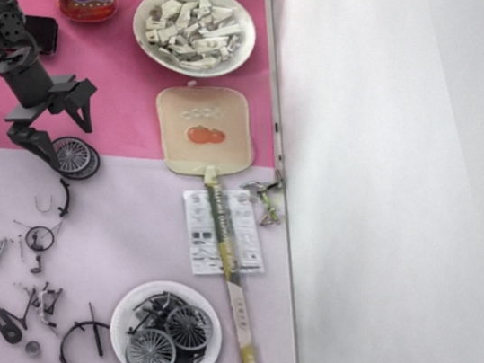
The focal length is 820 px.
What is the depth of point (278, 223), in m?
1.22
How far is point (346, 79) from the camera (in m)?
1.02
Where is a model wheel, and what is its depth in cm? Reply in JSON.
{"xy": [67, 152], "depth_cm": 124.1}
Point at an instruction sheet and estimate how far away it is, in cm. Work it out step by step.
Position in the image: (206, 243)
Edges: (188, 233), (215, 230)
Size in pixels = √((215 − 188)² + (233 − 230)²) = 27 px
True size ≈ 4.0 cm
Depth = focal length × true size ÷ size in pixels = 820 × 4.0 ÷ 27 = 121.5 cm
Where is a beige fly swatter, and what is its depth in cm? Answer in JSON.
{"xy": [192, 137], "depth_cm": 129.1}
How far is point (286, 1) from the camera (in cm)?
138.9
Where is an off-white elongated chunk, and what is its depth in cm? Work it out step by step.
Position in the image: (200, 49)
Edges: (193, 49), (227, 43)
Size in pixels = √((227 − 193)² + (49 − 43)²) = 35 px
True size ≈ 6.0 cm
Depth = focal length × true size ÷ size in pixels = 820 × 6.0 ÷ 35 = 140.6 cm
